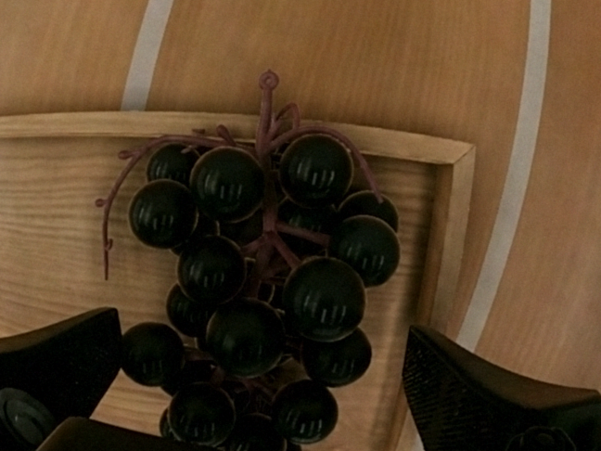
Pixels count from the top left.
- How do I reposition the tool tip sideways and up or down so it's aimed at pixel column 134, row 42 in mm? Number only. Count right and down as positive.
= [-56, -108]
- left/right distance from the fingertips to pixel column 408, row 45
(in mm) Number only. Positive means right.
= +56
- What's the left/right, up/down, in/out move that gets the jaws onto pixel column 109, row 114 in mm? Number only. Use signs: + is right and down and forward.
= [-52, -75, +12]
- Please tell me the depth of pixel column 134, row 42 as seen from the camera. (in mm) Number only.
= 132
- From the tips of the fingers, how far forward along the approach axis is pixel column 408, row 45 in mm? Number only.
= 39
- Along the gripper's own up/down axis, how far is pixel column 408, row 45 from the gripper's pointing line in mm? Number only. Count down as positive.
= -104
